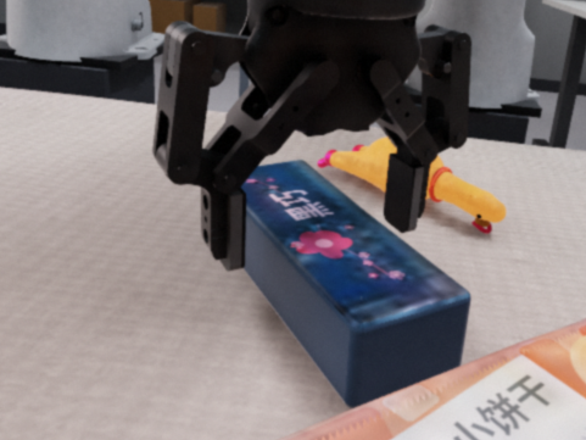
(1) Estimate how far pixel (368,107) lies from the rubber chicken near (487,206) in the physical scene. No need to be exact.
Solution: 14 centimeters.
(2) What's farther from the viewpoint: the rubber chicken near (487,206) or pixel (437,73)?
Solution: The rubber chicken near (487,206).
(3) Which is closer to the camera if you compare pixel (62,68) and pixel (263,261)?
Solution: Pixel (263,261).
